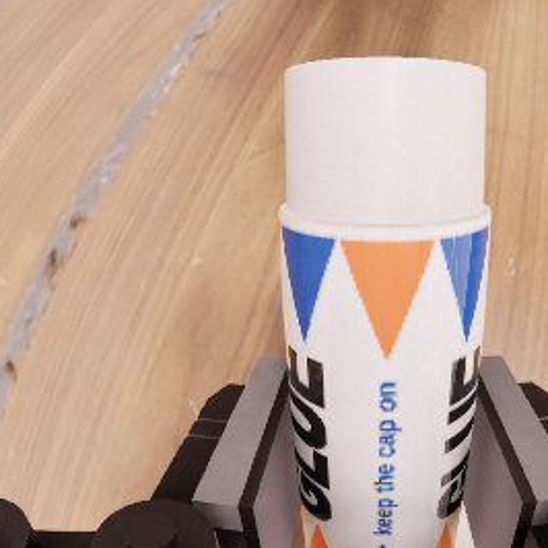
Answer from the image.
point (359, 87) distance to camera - 43mm
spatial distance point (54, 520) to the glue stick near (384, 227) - 214mm
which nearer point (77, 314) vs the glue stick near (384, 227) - the glue stick near (384, 227)
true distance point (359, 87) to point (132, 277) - 193mm
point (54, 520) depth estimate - 184mm
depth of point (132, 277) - 220mm
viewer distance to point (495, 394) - 59mm
